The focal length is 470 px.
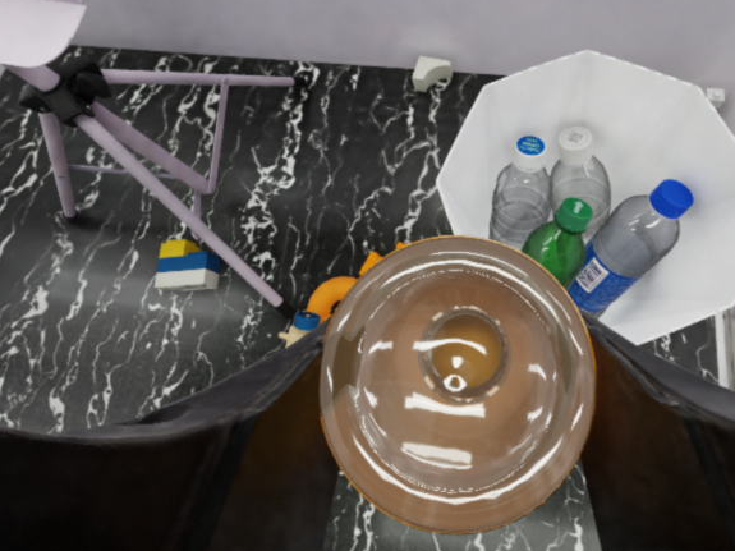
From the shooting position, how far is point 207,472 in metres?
0.076

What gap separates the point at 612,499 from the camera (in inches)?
3.98

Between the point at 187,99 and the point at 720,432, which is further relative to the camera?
the point at 187,99

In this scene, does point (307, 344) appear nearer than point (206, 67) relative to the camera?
Yes

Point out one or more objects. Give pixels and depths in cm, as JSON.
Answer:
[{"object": "orange plastic bottle", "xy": [413, 400], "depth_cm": 11.1}]

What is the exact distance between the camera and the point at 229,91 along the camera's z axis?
0.743 metres

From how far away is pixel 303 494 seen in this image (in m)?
0.108

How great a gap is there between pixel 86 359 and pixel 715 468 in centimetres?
74.8

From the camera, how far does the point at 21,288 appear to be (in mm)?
748

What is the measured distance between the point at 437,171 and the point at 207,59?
43.0cm

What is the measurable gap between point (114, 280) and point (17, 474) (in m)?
0.732

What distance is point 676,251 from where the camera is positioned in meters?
0.374

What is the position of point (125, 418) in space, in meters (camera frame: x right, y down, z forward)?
(-0.274, 0.158, 0.668)

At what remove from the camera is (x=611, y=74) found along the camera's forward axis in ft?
1.040

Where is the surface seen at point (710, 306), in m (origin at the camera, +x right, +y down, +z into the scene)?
(0.229, 0.021, 0.278)

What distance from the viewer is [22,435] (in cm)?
4.7

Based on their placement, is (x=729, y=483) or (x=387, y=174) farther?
(x=387, y=174)

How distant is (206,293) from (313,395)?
1.963 ft
